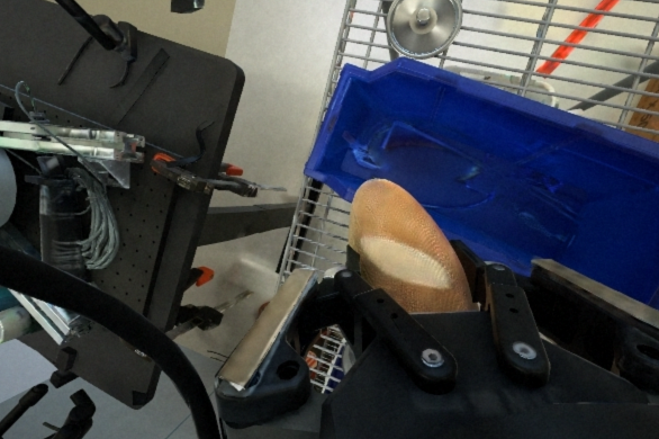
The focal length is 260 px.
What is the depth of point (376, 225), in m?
0.142
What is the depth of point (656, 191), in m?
0.238
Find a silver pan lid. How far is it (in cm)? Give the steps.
Location: (413, 10)
Edges: (385, 20), (461, 20)
Size in the image = 461 - 385 = 76 px
Actual size ≈ 9.9 cm
Distance = focal length × actual size / size in the image = 260 × 9.9 / 76 = 33.9 cm
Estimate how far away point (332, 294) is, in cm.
11.4
